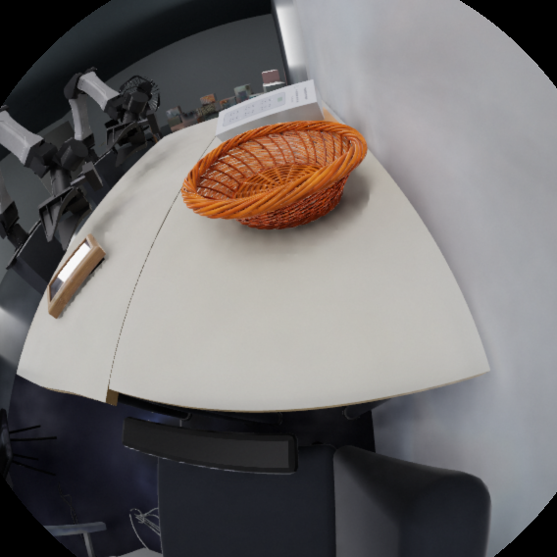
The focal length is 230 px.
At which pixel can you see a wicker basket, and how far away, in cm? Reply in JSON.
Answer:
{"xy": [281, 180], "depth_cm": 36.4}

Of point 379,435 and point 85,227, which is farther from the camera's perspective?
point 379,435

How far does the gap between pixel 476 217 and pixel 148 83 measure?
7.010 ft

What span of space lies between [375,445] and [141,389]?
2.822 ft

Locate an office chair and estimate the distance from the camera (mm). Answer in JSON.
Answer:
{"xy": [372, 504], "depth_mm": 100}

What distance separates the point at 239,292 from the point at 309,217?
0.429 feet

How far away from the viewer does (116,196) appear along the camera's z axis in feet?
1.928

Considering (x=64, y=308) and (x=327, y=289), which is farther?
(x=64, y=308)

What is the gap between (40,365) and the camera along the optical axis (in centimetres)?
25.0

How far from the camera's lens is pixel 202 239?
32.7cm

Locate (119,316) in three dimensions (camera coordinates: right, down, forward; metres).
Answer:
(-0.226, 0.050, 0.273)

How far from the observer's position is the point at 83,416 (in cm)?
90.9

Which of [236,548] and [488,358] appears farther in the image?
[236,548]

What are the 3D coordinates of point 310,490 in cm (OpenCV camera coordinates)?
(6.0, 42.0, 32.3)

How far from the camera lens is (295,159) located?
0.397m

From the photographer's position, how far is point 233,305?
24.6 cm

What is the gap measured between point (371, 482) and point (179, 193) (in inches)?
21.70

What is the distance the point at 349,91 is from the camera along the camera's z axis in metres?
0.477

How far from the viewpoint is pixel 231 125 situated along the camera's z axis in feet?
1.602
